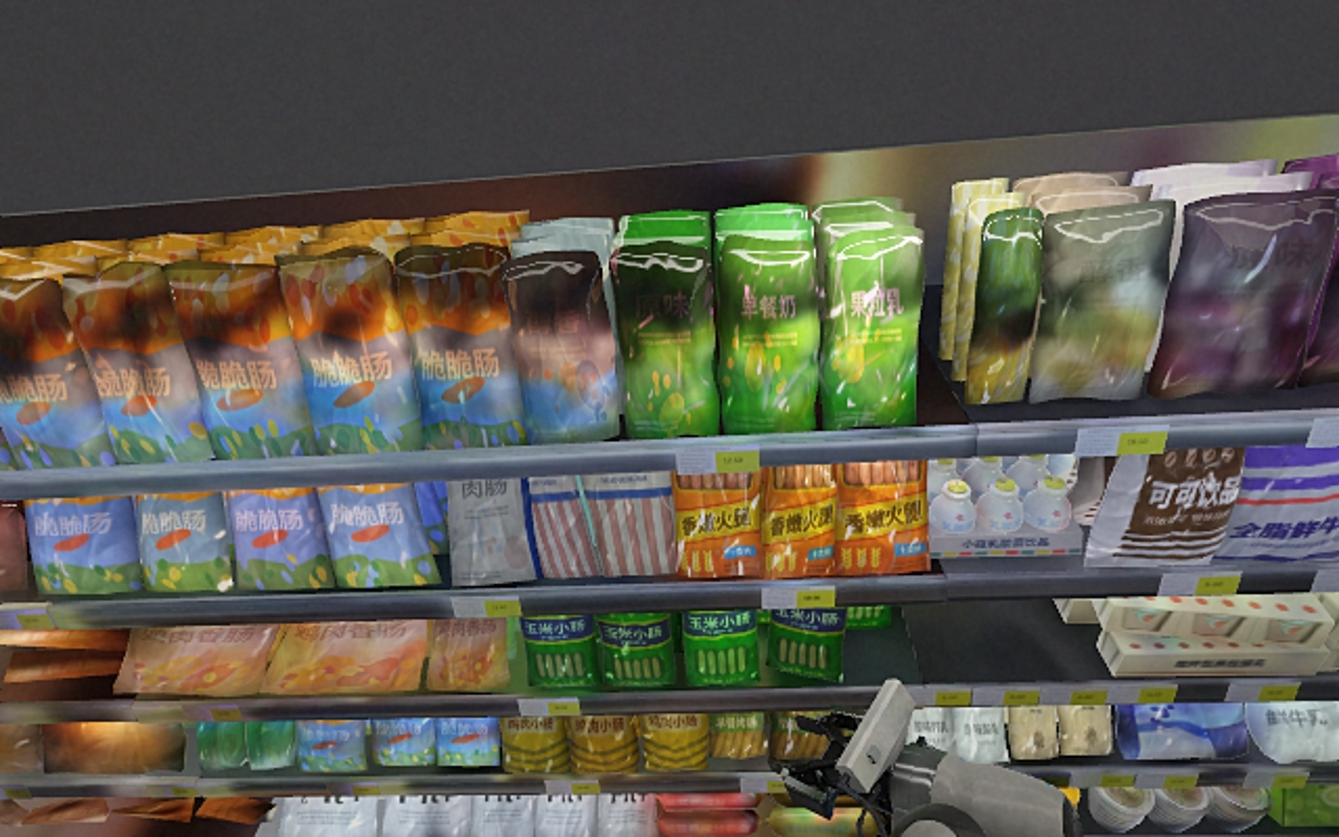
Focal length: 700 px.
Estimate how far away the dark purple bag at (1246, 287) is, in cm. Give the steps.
True size: about 20.7 cm
Edges: (1224, 393), (1266, 192)
Size in pixels = sqrt((1266 - 1224)^2 + (393 - 192)^2) = 205 px
Depth = focal length * true size / size in pixels = 700 * 20.7 / 205 = 70.7 cm
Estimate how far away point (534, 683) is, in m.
1.057
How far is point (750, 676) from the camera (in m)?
1.029
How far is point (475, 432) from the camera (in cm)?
79.3
